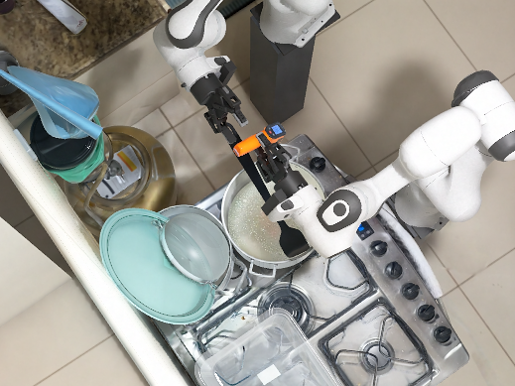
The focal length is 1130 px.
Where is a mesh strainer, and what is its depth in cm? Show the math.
Location: (197, 239)
Opposite edges: (183, 213), (208, 281)
Size in pixels = sqrt((208 - 183)**2 + (281 - 213)**2) = 72 px
Actual size ~ 18.9 cm
Depth = focal length * actual size / size in pixels = 1130 * 18.9 / 72 = 296.6 cm
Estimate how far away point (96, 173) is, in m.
3.58
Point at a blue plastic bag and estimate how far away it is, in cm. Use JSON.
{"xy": [61, 120], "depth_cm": 288.5}
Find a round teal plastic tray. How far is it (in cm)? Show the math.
Location: (138, 242)
Opposite edges: (115, 212), (189, 323)
Size in pixels = sqrt((189 - 115)**2 + (323 - 212)**2) = 133 px
Actual size ~ 34.1 cm
Depth = focal length * actual size / size in pixels = 1130 * 34.1 / 133 = 289.7 cm
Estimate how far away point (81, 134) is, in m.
3.08
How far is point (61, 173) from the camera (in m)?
3.40
